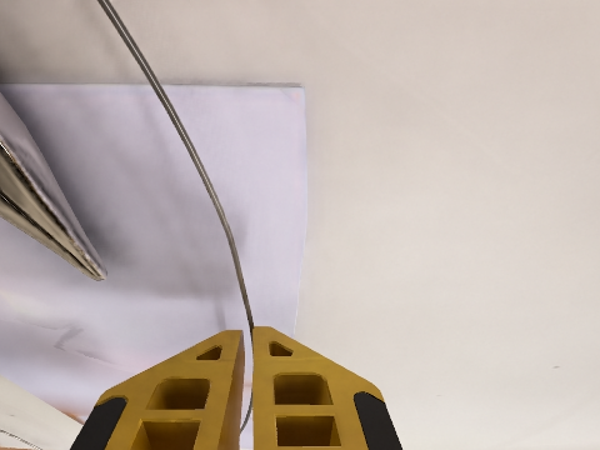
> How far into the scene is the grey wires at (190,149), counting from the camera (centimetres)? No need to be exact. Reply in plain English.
Estimated at 8 centimeters.
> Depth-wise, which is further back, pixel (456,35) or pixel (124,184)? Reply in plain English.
Probably pixel (124,184).
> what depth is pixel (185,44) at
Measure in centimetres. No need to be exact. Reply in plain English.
I'd estimate 8 centimeters.
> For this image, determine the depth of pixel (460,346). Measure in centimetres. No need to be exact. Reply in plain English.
Roughly 16 centimeters from the viewpoint.
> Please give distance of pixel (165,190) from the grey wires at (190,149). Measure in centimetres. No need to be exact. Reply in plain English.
Around 3 centimeters.
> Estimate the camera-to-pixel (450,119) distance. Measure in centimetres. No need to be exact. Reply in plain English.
I'd estimate 10 centimeters.
